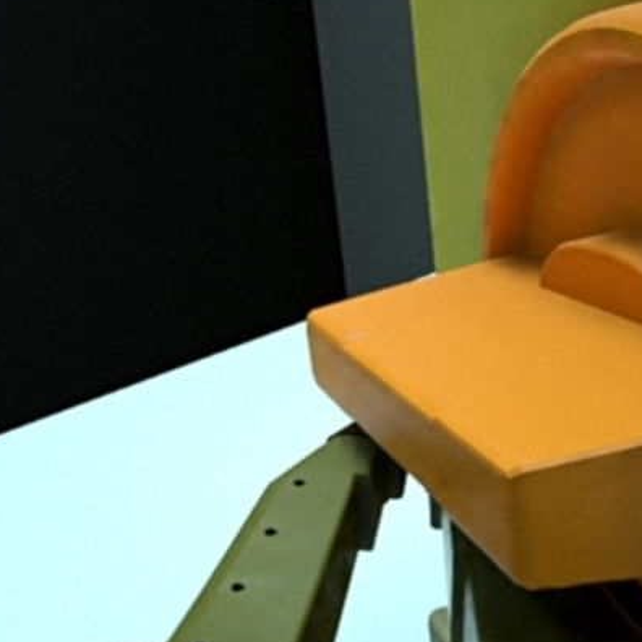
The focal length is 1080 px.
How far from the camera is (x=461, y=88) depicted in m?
0.202

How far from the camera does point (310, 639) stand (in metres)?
0.124

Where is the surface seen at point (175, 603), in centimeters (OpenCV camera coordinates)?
(-5.7, 11.2, 43.4)

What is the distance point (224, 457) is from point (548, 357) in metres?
0.453

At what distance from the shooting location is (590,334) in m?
0.128

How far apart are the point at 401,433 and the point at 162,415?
52.0 centimetres

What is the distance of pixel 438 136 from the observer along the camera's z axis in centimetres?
21.8

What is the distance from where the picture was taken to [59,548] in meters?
0.491

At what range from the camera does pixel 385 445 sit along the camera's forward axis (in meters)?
0.134

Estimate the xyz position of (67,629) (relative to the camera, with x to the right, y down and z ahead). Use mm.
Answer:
(-98, 119, 426)

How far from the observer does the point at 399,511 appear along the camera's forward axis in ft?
1.586

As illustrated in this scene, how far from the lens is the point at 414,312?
153 millimetres

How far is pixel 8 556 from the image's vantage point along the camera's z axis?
0.490 m

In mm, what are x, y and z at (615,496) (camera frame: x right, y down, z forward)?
(27, 16, 98)
